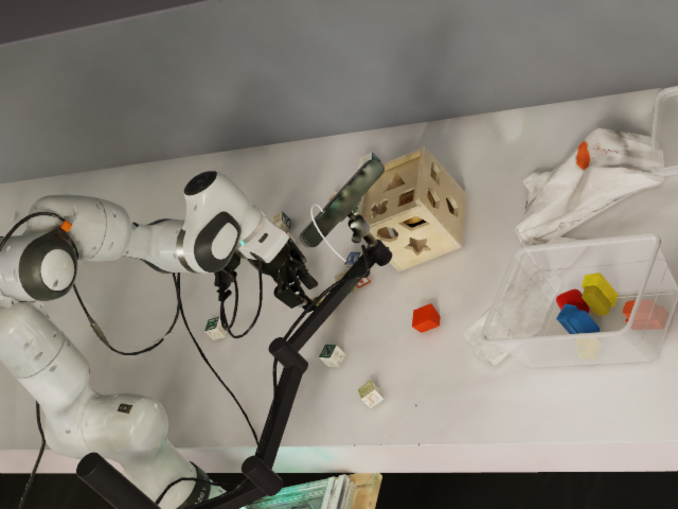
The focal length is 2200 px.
### Find the distance between the letter block seen at column 328, row 351 and the camera.
Around 4.02 meters

### Can you tell how far the yellow brick seen at column 591, row 293 is from the camera?
Around 3.64 meters

### From this vantage point, how far off is the red block seen at column 420, row 321?
Around 3.92 meters

### Check: the crumpled white bag seen at column 619, row 172 nearer than 5 meters to camera?
Yes

### Quick one: the spot at pixel column 90, row 432 nearer the lens than the spot at pixel column 42, row 136?
Yes

### How far from the camera would you say the spot at pixel column 110, row 319 is?
Around 4.59 meters

### Find the distance between the spot at pixel column 369, row 14 and the camera.
Around 4.13 meters

